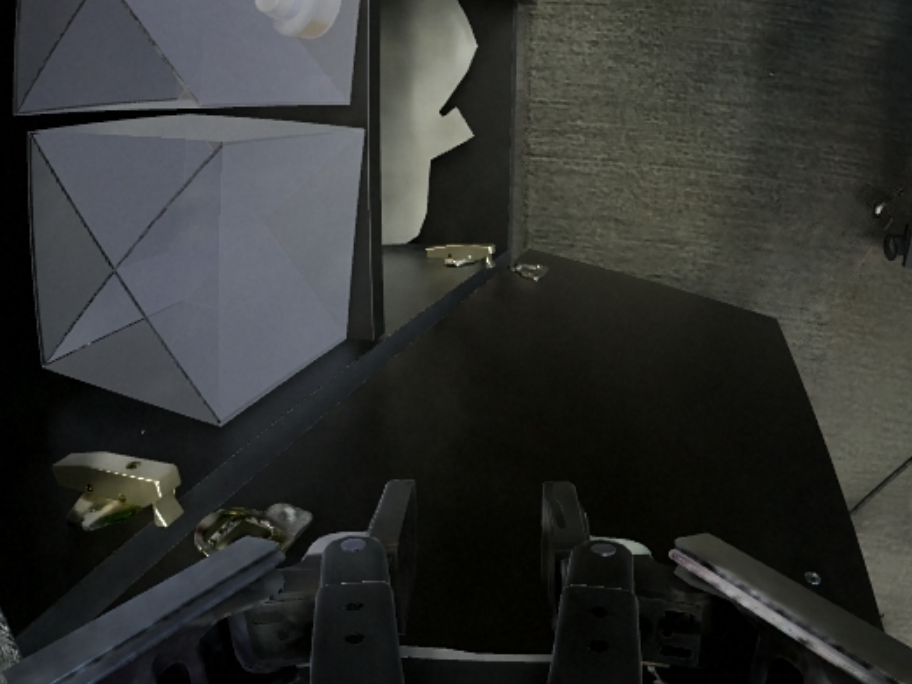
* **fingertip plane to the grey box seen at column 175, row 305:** 8.2 inches
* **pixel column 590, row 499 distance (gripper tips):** 7.2 inches
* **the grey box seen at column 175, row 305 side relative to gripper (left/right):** left
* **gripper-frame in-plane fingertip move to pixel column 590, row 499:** right by 2.2 inches; down by 2.3 inches
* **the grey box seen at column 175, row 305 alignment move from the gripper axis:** left by 6.9 inches; up by 1.5 inches
